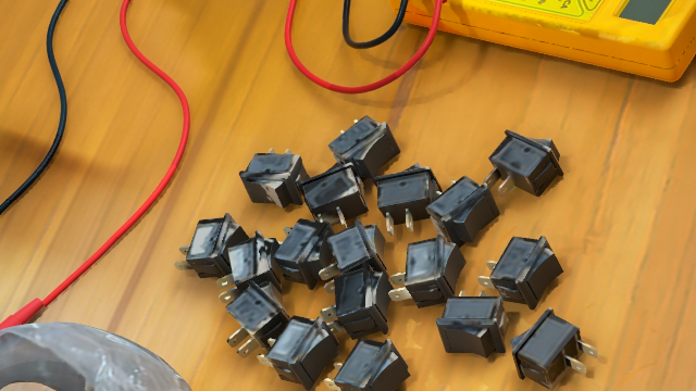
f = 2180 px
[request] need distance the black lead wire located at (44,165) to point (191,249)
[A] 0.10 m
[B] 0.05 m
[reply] [A] 0.10 m
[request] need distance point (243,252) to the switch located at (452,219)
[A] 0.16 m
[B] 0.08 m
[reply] [B] 0.08 m
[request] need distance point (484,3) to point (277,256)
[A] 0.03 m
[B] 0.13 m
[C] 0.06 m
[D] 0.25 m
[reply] [B] 0.13 m
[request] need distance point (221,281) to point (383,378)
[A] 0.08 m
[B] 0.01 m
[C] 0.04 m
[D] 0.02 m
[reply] [A] 0.08 m
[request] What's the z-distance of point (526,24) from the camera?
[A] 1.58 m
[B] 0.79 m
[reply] [B] 0.79 m
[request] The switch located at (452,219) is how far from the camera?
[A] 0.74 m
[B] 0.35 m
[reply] [A] 0.74 m
